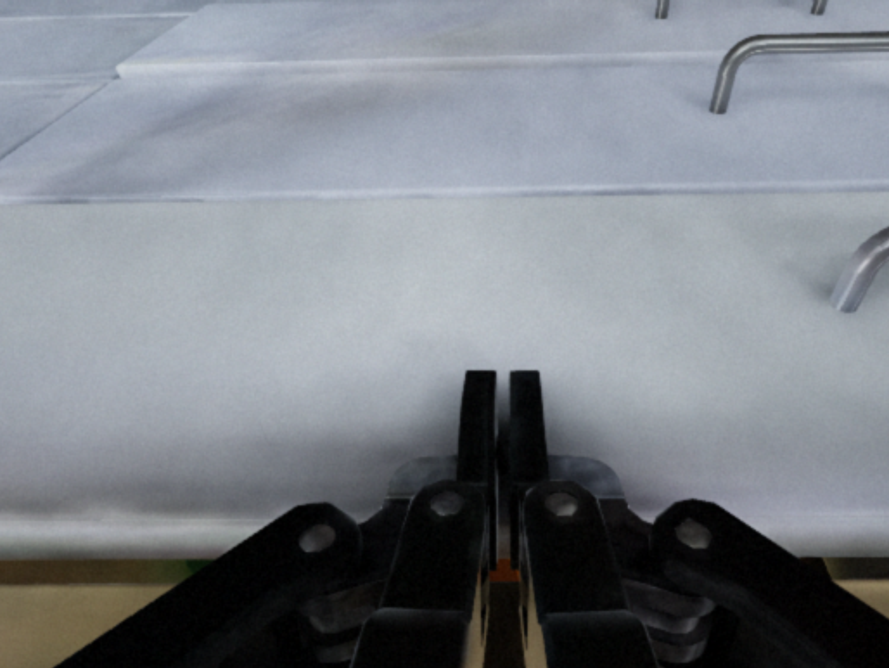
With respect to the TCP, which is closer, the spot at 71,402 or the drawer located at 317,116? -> That's the spot at 71,402.
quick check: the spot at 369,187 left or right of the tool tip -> Left, as far as I can tell.
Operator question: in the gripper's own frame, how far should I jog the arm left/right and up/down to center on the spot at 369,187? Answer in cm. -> It's 5 cm left and 2 cm up in the gripper's frame.
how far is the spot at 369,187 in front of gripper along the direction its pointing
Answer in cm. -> Estimated 12 cm.
